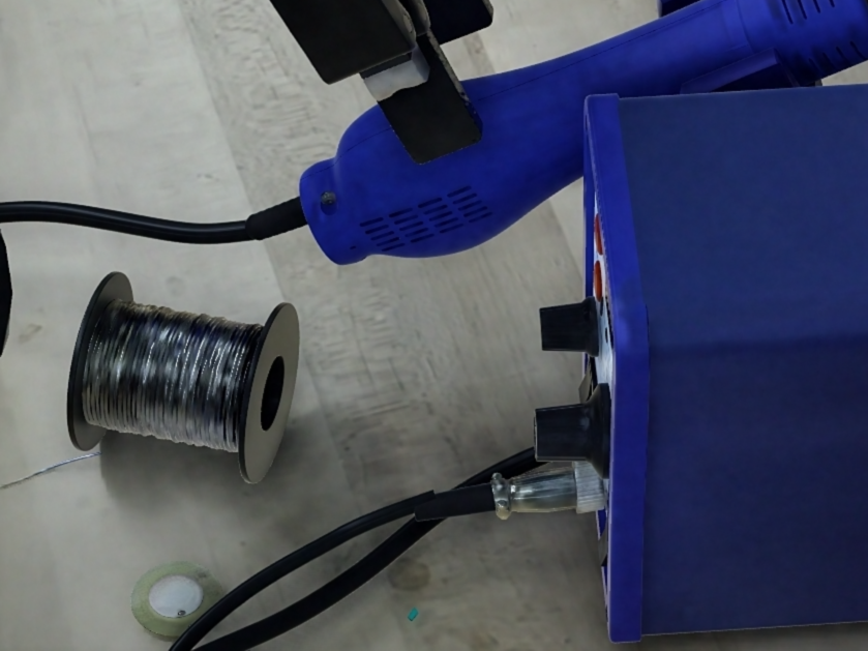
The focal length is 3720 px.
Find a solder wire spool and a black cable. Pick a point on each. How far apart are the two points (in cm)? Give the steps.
Solder wire spool: at (171, 350), depth: about 109.9 cm
Black cable: at (237, 597), depth: about 107.2 cm
Difference across the image: about 7.4 cm
Depth difference = 109.9 - 107.2 = 2.7 cm
Straight-line distance = sqrt(difference across the image^2 + depth difference^2) = sqrt(7.4^2 + 2.7^2) = 7.9 cm
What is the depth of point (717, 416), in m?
1.006
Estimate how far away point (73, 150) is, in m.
1.216
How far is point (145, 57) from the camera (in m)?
1.244
